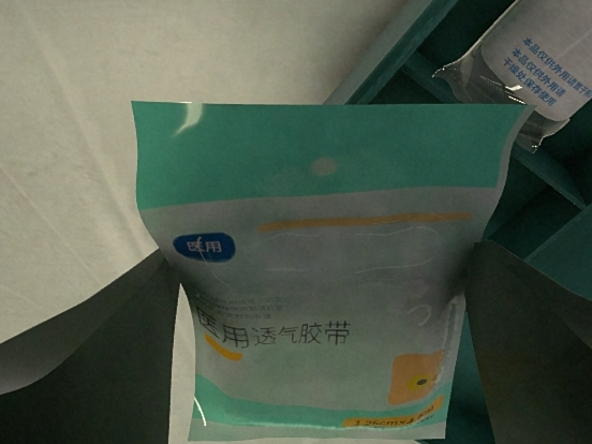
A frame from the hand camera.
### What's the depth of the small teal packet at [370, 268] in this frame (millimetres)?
138

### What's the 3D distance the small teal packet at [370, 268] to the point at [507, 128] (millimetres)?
40

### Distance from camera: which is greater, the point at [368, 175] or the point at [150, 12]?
point at [150, 12]

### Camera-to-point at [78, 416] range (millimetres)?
94

